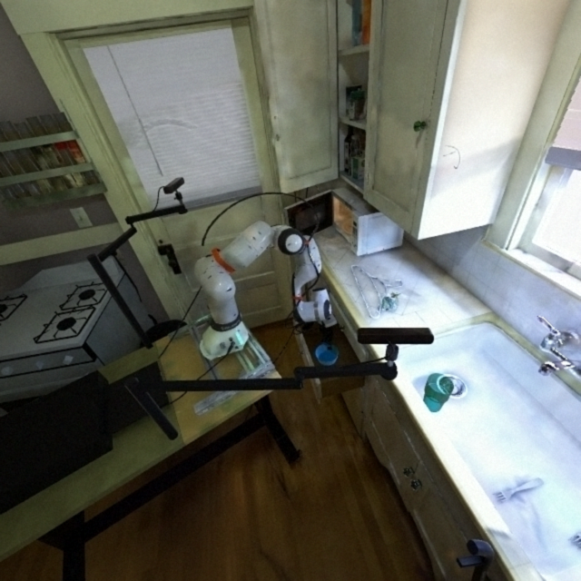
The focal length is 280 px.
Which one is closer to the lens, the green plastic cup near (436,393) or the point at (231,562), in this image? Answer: the green plastic cup near (436,393)
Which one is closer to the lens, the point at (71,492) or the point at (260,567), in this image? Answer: the point at (71,492)
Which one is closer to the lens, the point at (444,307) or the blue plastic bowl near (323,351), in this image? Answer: the point at (444,307)
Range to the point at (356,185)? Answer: 1.56 metres
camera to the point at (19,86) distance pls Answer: 1.25 metres
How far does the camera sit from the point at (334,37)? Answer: 1.34 metres
